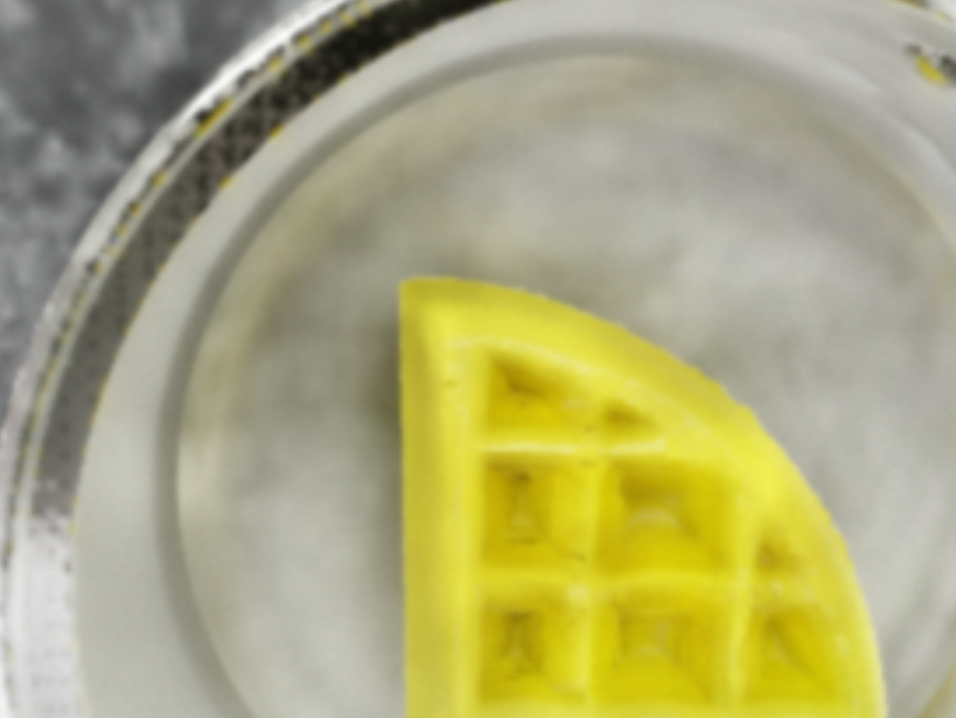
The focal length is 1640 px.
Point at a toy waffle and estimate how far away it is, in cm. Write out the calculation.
Position in the image: (541, 471)
Opposite edges: (402, 515), (825, 511)
Size in the image = sqrt((825 - 402)^2 + (515 - 511)^2) = 423 px
True size ≈ 6.9 cm
Depth = focal length * true size / size in the image = 1640 * 6.9 / 423 = 26.8 cm
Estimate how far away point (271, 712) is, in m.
0.30
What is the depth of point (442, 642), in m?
0.27
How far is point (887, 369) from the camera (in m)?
0.30
